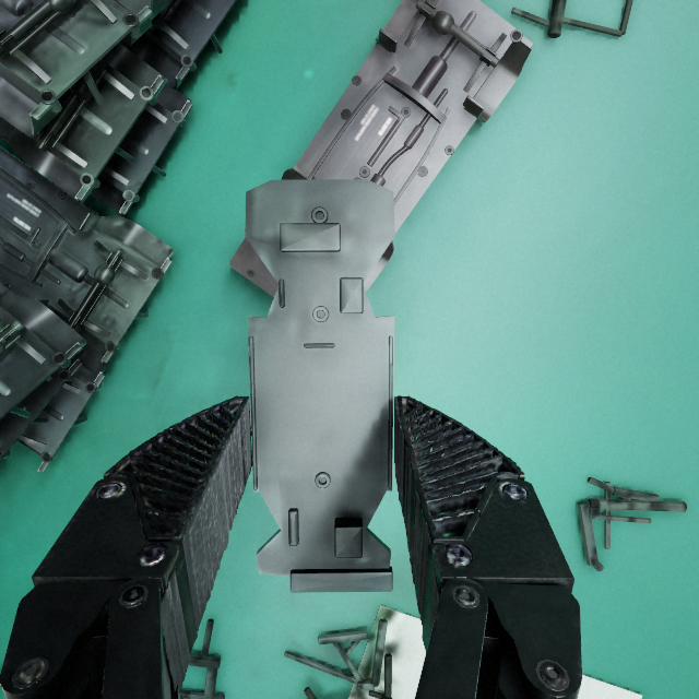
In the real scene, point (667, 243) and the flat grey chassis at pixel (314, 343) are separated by 0.26 m, point to point.
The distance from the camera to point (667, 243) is 0.30 m.
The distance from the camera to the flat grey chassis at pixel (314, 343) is 0.15 m.
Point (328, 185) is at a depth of 0.15 m.
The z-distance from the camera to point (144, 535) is 0.10 m.
